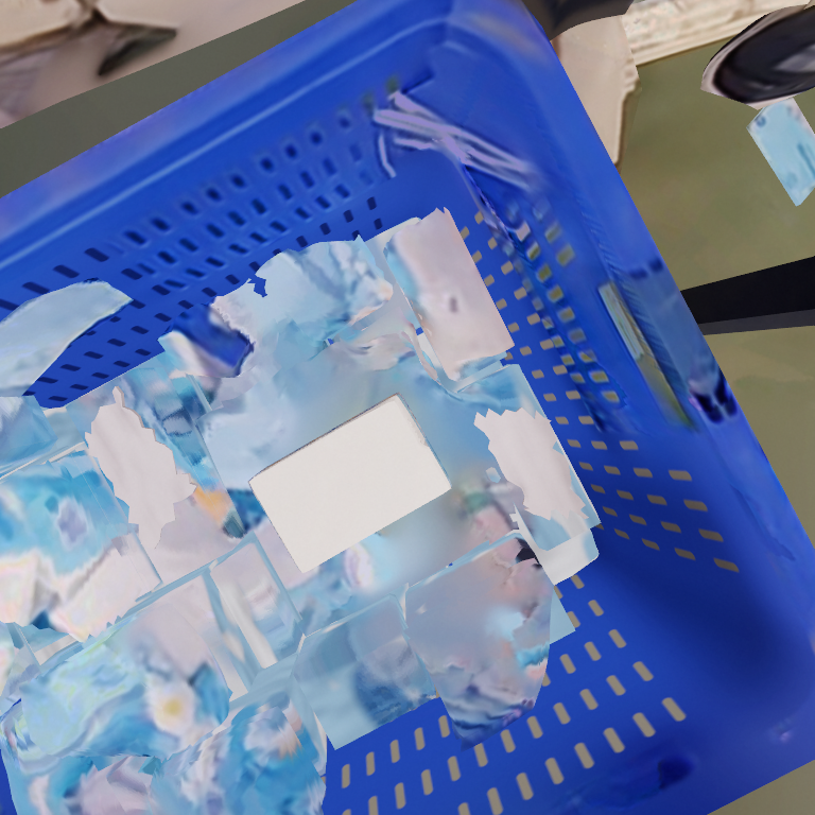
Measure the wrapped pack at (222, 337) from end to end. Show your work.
Physical size: about 9.7 cm
Edge pixels: (175, 366), (269, 310)
Size in the image = sqrt((269 - 175)^2 + (366 - 310)^2) = 109 px
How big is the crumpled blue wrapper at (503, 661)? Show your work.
Physical size: about 10.4 cm
Edge pixels: (467, 589), (528, 711)
Size in the image = sqrt((528 - 467)^2 + (711 - 589)^2) = 136 px
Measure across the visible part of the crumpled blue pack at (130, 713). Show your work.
Physical size: about 9.9 cm
Edge pixels: (92, 644), (155, 757)
Size in the image = sqrt((155 - 92)^2 + (757 - 644)^2) = 129 px
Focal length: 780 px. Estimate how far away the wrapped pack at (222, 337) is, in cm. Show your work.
Distance from the camera = focal length * physical size / size in the image = 780 * 9.7 / 109 = 69.4 cm
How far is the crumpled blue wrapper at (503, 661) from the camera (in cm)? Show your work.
Distance from the camera = focal length * physical size / size in the image = 780 * 10.4 / 136 = 59.6 cm
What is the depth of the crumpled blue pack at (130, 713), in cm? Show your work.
Distance from the camera = focal length * physical size / size in the image = 780 * 9.9 / 129 = 59.9 cm
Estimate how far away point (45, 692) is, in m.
0.587
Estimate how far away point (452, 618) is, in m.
0.610
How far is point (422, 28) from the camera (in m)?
0.450
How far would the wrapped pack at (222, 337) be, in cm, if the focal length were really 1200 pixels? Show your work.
Distance from the camera = focal length * physical size / size in the image = 1200 * 9.7 / 109 = 106.8 cm
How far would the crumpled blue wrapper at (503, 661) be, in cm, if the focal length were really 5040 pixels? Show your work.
Distance from the camera = focal length * physical size / size in the image = 5040 * 10.4 / 136 = 385.4 cm
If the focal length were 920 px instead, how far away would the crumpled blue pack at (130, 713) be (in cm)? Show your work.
Distance from the camera = focal length * physical size / size in the image = 920 * 9.9 / 129 = 70.6 cm
